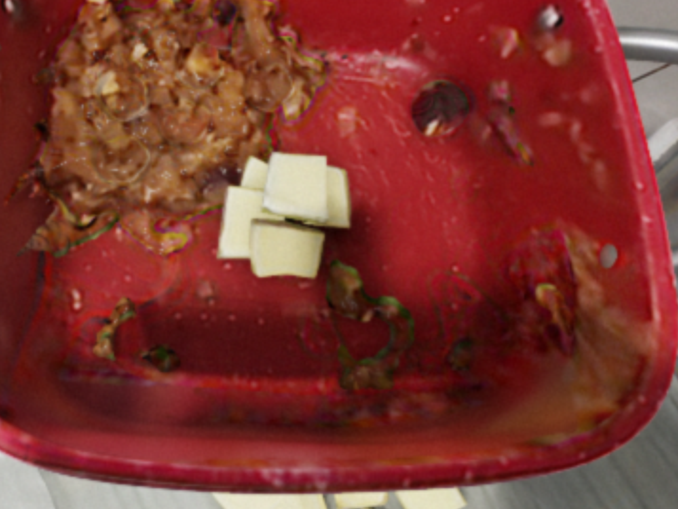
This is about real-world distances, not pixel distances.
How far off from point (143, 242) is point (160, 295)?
1.06 inches

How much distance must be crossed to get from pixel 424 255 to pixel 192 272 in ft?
0.350

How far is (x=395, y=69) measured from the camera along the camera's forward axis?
0.399 m

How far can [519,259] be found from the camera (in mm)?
350

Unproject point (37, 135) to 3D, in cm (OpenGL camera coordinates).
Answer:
(-13.5, 5.3, -32.6)

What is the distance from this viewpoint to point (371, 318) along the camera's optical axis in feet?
1.148

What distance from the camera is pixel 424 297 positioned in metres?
0.358

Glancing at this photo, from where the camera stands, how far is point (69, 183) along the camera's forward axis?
13.23 inches

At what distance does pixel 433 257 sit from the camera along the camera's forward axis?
366 millimetres

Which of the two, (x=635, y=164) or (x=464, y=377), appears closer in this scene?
(x=635, y=164)

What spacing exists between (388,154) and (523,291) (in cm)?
9.1

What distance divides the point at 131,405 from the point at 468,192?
0.185m

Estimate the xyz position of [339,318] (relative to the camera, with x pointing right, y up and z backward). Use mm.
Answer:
(-1, -28, -347)

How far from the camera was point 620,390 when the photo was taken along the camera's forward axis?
265mm

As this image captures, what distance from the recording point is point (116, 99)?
33.7 cm

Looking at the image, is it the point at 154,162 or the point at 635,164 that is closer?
the point at 635,164

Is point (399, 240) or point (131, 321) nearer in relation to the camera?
point (131, 321)
